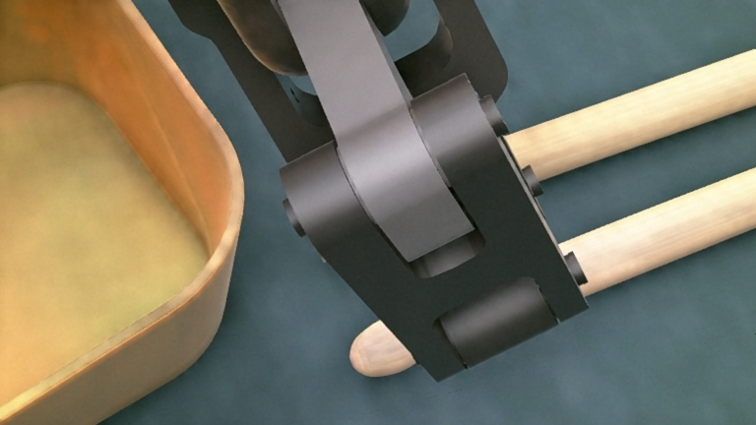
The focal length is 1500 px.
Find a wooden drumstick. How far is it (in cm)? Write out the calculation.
Pixel: (620, 119)
Endpoints: (630, 92), (647, 142)
Size in the image = sqrt((647 - 630)^2 + (142 - 92)^2) = 53 px
Physical size ≈ 1.5 cm
Depth = focal length * physical size / size in the image = 1500 * 1.5 / 53 = 42.5 cm
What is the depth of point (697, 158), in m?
0.424
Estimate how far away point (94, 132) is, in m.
0.413
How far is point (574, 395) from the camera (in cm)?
39.1
